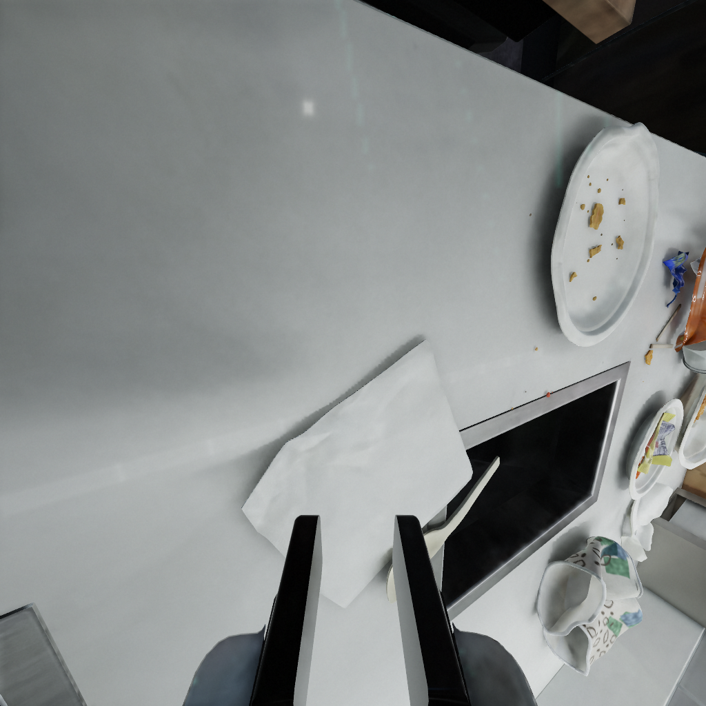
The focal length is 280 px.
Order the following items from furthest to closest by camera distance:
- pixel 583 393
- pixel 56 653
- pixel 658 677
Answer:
pixel 658 677
pixel 583 393
pixel 56 653

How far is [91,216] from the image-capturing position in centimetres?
8.3

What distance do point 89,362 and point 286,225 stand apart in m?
0.081

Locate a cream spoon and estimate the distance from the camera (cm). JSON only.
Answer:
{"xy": [436, 538], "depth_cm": 19.8}

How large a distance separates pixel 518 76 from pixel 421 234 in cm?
10.0

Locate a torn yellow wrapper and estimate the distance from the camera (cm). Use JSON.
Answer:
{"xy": [656, 449], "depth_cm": 39.2}

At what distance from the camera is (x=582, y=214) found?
0.654ft

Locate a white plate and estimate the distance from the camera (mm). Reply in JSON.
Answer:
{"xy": [616, 271], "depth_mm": 240}

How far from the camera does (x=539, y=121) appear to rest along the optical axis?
16.2 cm

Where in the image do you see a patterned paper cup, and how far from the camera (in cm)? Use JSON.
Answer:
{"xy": [581, 573], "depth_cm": 36.6}

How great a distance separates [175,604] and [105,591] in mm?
29

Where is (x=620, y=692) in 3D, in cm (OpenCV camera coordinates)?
(41.5, 52.6, 43.5)

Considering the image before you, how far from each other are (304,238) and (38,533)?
0.451ft

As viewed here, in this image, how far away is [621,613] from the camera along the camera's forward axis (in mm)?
358

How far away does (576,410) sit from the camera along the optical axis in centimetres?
34.6

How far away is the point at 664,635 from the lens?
1.637ft

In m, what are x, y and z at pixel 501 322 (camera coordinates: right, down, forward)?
(0.098, -0.020, 0.186)

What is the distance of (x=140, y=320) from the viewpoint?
94 mm

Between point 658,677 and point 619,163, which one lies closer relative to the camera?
point 619,163

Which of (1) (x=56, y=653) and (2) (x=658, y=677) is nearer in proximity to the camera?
(1) (x=56, y=653)

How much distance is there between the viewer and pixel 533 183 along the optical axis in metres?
0.171
